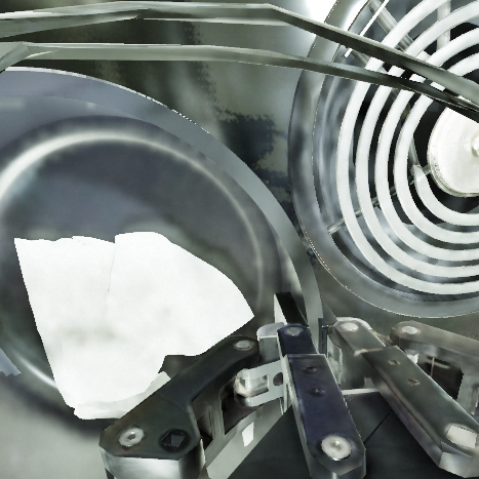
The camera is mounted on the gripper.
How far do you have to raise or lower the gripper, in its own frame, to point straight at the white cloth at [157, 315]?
down: 1.7 cm
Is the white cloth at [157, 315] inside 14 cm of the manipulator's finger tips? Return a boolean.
true
